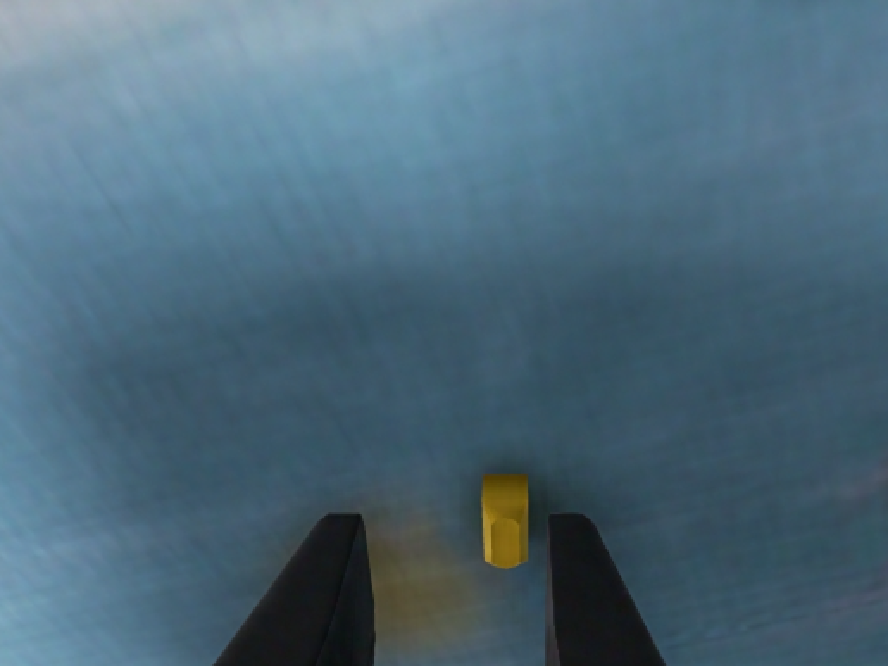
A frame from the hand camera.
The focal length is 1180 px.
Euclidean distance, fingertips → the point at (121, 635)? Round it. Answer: 4 cm
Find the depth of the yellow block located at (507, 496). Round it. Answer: 10 cm
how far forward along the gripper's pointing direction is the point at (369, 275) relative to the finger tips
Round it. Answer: 1 cm
